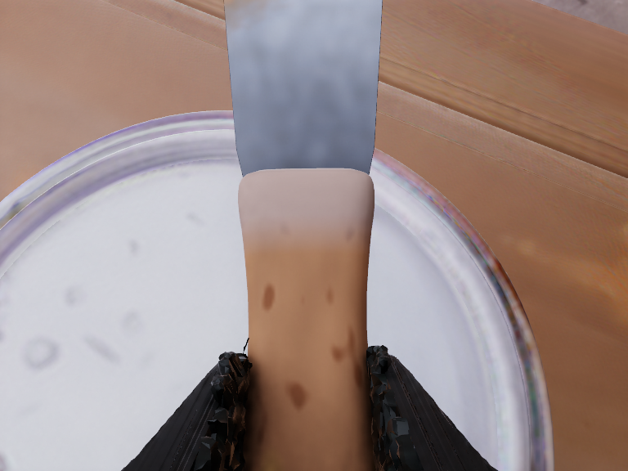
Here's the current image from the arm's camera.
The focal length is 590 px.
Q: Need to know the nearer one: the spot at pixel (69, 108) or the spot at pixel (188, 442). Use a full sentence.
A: Looking at the spot at pixel (69, 108) and the spot at pixel (188, 442), what sits nearer the lens is the spot at pixel (188, 442).
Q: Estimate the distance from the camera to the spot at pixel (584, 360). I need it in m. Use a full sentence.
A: The depth of the spot at pixel (584, 360) is 0.359 m.
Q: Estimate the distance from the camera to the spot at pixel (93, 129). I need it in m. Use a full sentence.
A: The estimated depth of the spot at pixel (93, 129) from the camera is 0.422 m.
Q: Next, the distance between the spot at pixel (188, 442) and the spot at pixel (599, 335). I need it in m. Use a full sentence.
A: In the real scene, the spot at pixel (188, 442) and the spot at pixel (599, 335) are separated by 0.354 m, point to point.
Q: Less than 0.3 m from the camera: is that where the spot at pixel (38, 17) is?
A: no
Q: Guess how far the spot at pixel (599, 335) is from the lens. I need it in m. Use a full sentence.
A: In this image, the depth of the spot at pixel (599, 335) is roughly 0.364 m.
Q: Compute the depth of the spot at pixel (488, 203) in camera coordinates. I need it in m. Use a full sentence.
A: From where the picture was taken, the spot at pixel (488, 203) is about 0.396 m away.
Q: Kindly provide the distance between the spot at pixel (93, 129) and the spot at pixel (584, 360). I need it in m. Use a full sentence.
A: Measured in 3D, the distance from the spot at pixel (93, 129) to the spot at pixel (584, 360) is 0.359 m.
